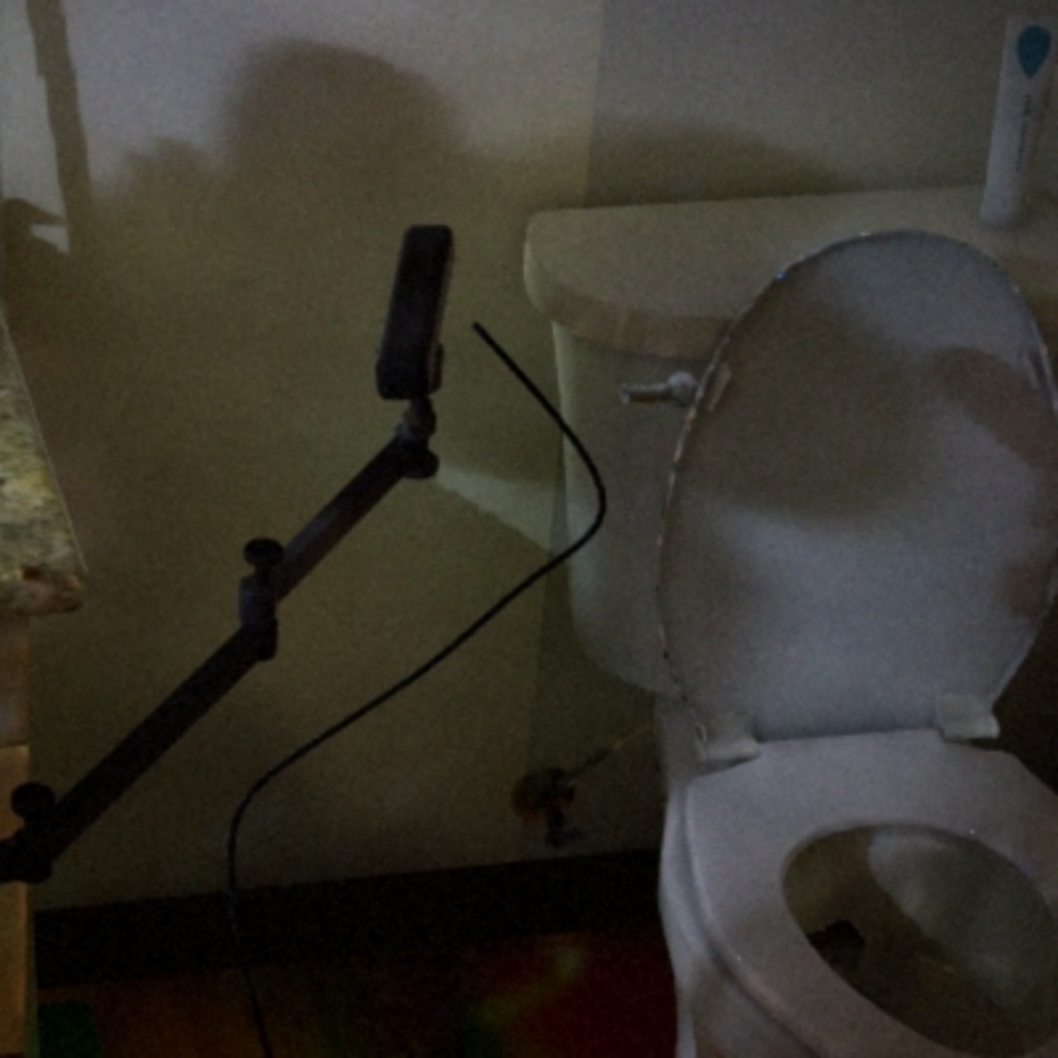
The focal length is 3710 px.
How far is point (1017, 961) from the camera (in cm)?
301.3
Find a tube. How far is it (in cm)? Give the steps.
Location: (1006, 162)
Opposite edges: (1006, 227), (1035, 16)
Size in pixels = sqrt((1035 - 1006)^2 + (227 - 16)^2) = 213 px
Physical size: about 17.8 cm
Depth = focal length * physical size / size in pixels = 3710 * 17.8 / 213 = 310.0 cm
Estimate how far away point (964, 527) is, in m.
3.000
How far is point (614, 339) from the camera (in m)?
2.922
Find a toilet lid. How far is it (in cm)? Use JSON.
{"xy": [884, 406], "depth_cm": 294.3}
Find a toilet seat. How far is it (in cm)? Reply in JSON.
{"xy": [736, 821], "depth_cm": 295.7}
